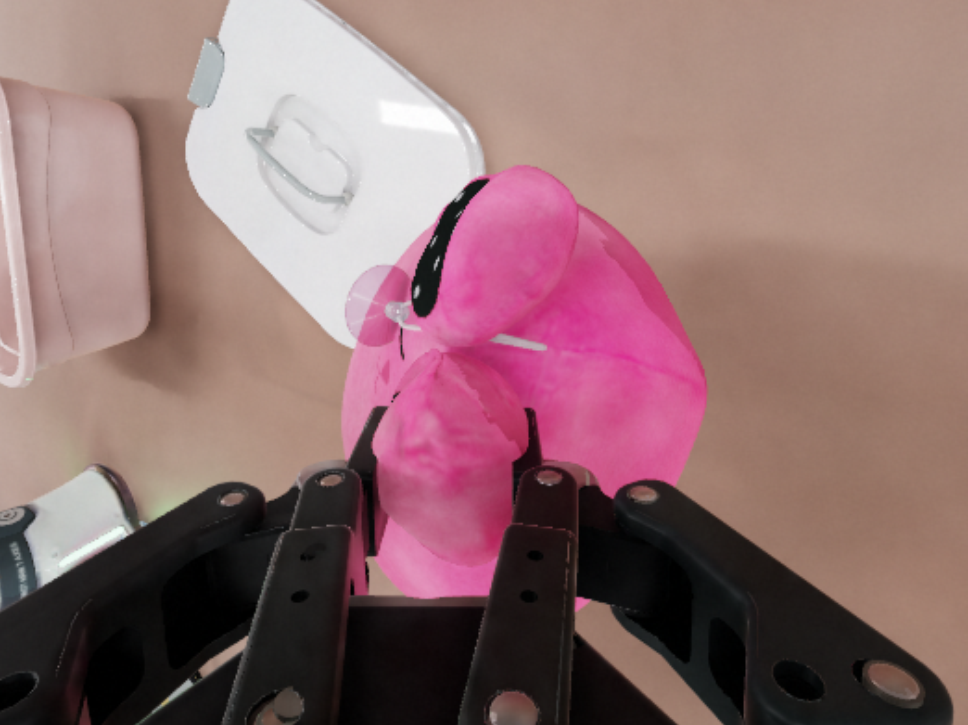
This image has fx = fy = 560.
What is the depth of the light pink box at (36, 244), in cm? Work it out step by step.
True span: about 29.3 cm
Endpoints: (15, 79), (53, 366)
Apparent span = sqrt((53 - 15)^2 + (366 - 79)^2) = 290 px
Distance from the camera = focal length * true span / apparent span = 560 * 29.3 / 290 = 56.6 cm
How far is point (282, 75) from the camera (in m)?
0.510
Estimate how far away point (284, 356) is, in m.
0.586
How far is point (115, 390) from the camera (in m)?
0.776
